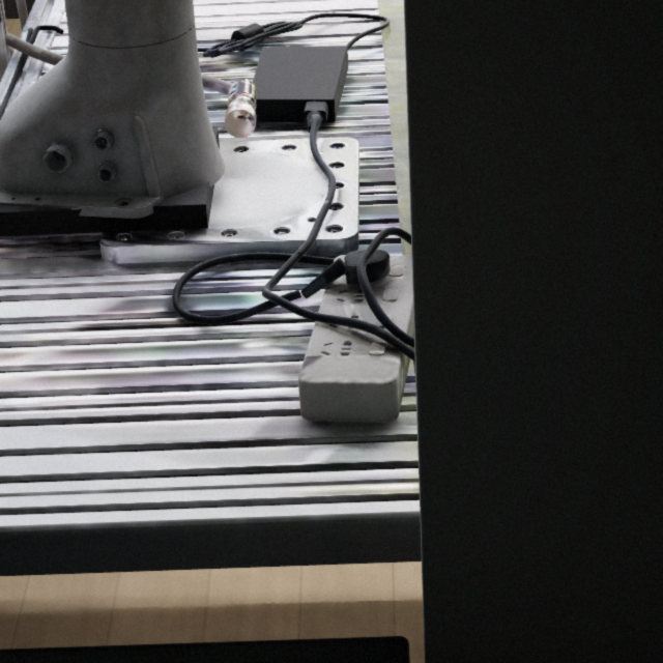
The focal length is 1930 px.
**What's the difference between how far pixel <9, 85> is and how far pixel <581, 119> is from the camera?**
94 centimeters

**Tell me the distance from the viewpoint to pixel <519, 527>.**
124 centimeters

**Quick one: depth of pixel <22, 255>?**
169 centimeters

